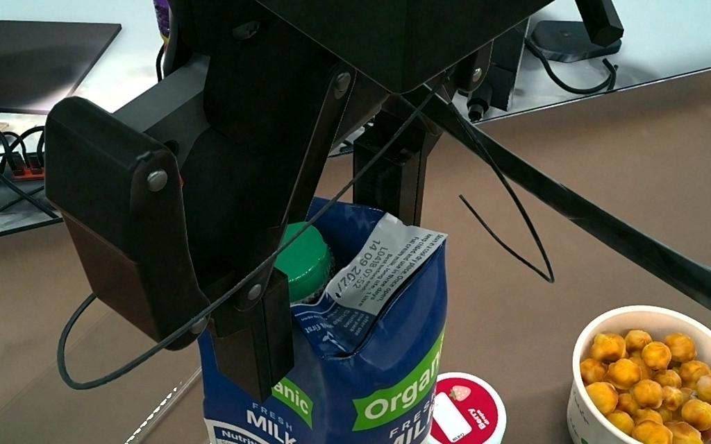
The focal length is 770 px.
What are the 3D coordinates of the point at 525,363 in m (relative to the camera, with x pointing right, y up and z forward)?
(0.133, -0.110, 0.601)

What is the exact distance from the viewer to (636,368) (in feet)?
1.719

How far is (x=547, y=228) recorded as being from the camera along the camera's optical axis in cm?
69.2

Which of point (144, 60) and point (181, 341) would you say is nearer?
point (181, 341)

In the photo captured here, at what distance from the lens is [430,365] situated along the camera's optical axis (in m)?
0.253

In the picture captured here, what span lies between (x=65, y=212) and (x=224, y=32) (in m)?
0.049

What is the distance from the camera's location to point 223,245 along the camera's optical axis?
0.619 ft

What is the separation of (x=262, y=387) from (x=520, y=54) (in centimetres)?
62.6

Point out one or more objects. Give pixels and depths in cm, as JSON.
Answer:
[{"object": "snack", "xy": [610, 346], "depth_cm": 53.5}]

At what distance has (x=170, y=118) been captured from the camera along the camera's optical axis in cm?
15.1

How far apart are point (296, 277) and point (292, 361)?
28 millimetres

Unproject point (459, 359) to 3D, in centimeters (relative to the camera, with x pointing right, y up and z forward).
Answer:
(8.1, -10.8, 60.2)

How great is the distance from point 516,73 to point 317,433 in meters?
0.577

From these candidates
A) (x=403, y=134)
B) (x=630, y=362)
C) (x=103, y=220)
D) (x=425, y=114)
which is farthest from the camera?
(x=630, y=362)

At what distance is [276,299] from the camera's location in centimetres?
21.2

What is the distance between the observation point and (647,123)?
0.782m

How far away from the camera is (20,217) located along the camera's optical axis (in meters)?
0.701

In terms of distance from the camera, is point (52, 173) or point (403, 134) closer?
point (52, 173)
